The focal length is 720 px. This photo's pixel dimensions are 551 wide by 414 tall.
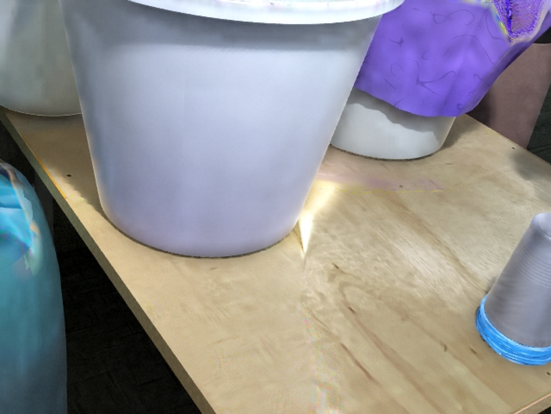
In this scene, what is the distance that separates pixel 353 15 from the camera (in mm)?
504

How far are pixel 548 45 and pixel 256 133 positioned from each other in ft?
2.409

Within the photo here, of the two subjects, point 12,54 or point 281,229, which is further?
point 12,54

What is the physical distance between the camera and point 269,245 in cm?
67.3

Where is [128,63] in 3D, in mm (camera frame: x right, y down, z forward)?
(-107, -104, 525)

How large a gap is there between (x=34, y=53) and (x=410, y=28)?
0.392 metres

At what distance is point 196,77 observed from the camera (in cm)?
51.6

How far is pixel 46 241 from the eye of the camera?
2.457 ft

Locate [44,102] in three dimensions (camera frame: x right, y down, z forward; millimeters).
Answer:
(-260, -118, 813)

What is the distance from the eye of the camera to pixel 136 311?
0.597 m

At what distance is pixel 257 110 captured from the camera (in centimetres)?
54.2

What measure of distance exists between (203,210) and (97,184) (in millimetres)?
122

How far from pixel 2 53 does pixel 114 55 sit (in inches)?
11.84

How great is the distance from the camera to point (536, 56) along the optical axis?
1119mm

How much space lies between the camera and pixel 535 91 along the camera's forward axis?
1.160 m

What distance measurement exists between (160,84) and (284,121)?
10.0cm

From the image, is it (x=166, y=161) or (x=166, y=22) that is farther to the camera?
(x=166, y=161)

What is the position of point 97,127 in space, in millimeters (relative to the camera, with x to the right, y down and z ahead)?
(-147, -66, 597)

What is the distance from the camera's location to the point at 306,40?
51.3 cm

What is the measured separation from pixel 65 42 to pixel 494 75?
456mm

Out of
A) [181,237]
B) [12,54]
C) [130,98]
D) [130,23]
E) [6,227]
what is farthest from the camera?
[12,54]

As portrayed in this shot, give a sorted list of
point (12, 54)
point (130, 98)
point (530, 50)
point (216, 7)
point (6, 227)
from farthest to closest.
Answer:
point (530, 50), point (12, 54), point (6, 227), point (130, 98), point (216, 7)
